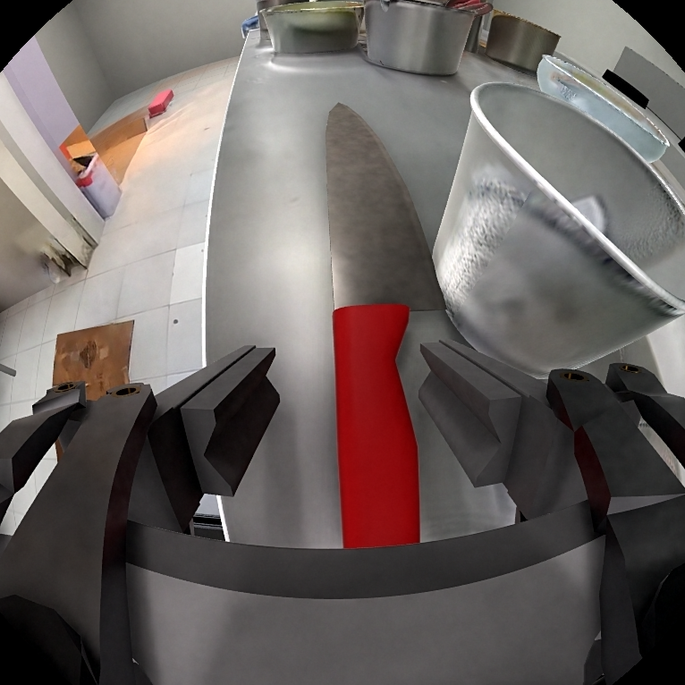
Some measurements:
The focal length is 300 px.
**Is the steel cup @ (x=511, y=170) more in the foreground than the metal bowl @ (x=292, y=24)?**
yes

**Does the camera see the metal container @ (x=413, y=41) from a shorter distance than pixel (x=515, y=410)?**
no

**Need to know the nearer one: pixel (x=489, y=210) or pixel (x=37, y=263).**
Pixel (x=489, y=210) is nearer.

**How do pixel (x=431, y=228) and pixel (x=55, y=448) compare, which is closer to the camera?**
Looks like pixel (x=431, y=228).

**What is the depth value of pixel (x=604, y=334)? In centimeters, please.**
About 7.4 cm from the camera.

